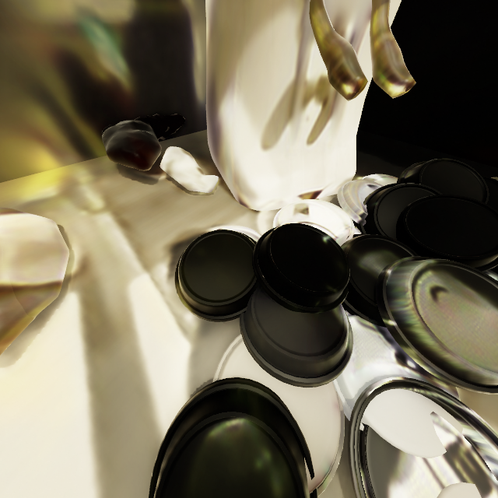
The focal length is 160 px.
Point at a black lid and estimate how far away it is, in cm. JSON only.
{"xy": [294, 284], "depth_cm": 11.3}
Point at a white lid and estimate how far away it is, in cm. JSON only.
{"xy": [322, 440], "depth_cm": 9.1}
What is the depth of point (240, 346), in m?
0.117
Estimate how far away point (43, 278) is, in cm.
13.9
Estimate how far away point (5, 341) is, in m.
0.112
